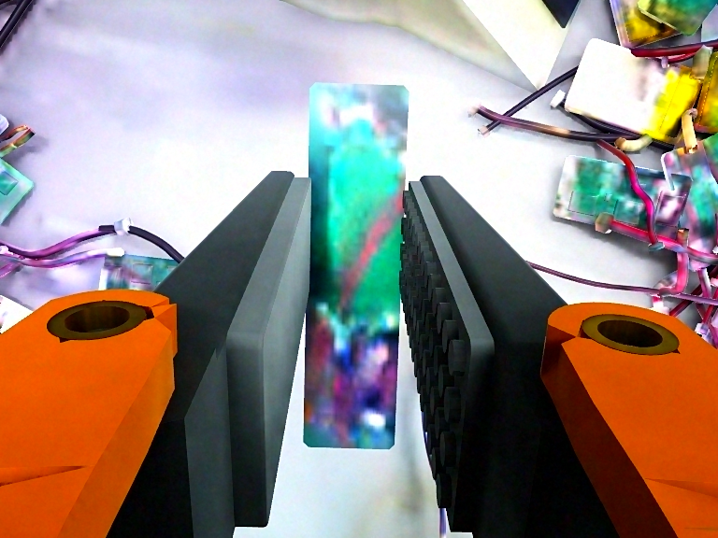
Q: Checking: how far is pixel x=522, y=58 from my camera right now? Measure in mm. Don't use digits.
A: One hundred seventy-three millimetres.
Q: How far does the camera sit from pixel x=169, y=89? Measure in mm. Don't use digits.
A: One hundred ninety-seven millimetres.
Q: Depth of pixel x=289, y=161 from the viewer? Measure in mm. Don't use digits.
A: One hundred ninety-two millimetres.
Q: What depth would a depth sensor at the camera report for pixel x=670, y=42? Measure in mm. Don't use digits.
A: One hundred eighty-one millimetres.
